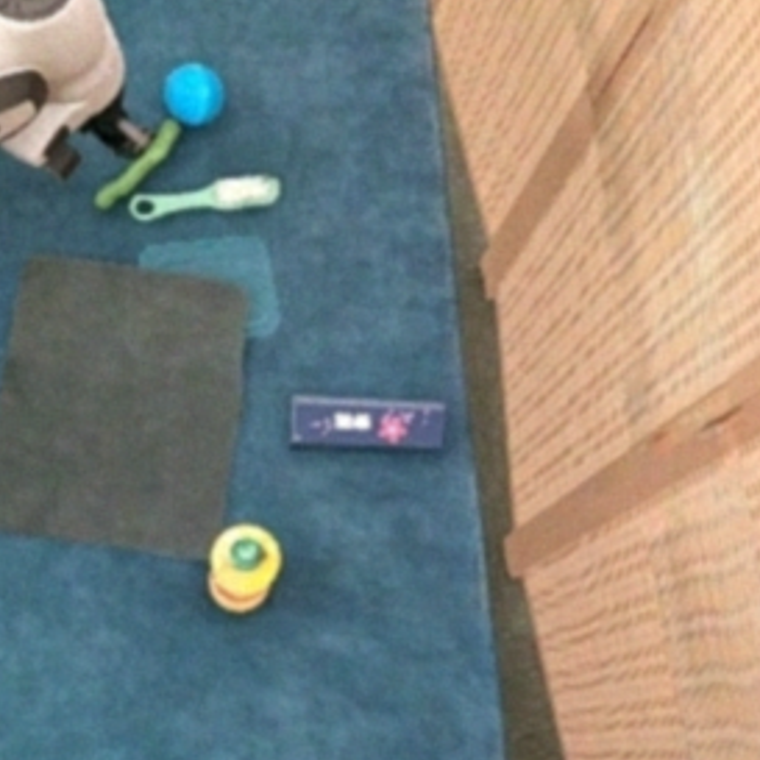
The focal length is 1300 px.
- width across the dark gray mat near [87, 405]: 0.24 m
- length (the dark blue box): 0.16 m
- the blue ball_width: 0.06 m
